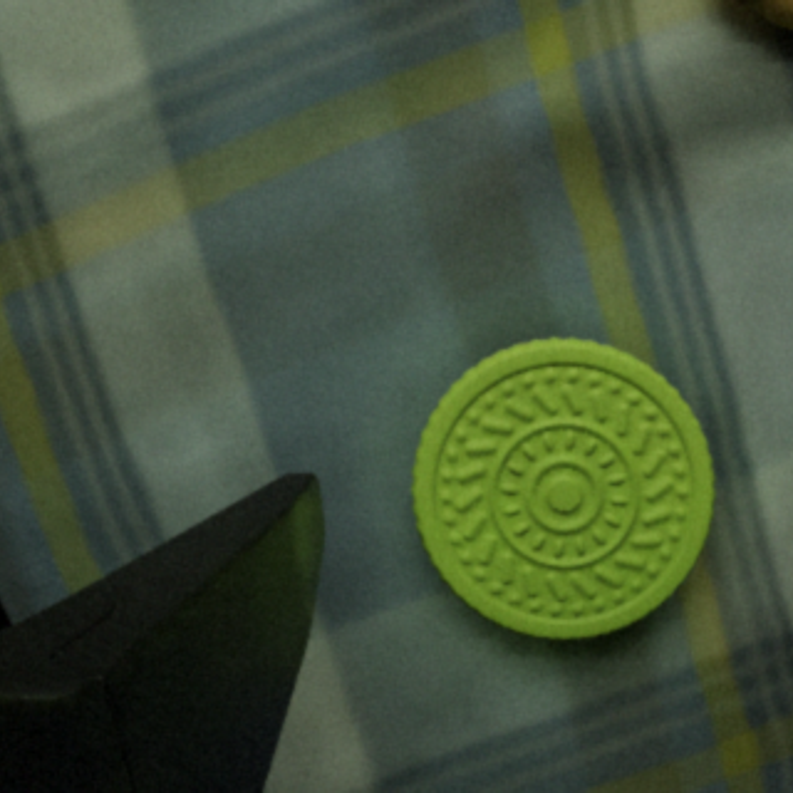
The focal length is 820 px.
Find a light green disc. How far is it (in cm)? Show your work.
Position in the image: (586, 538)
Endpoints: (428, 422), (698, 557)
Span in pixels = sqrt((698 - 428)^2 + (557 - 422)^2) = 302 px
Physical span ≈ 4.4 cm
Distance from the camera = focal length * physical span / span in pixels = 820 * 4.4 / 302 = 11.9 cm
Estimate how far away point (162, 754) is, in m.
0.065
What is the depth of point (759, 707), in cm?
13.0
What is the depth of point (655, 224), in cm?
12.1
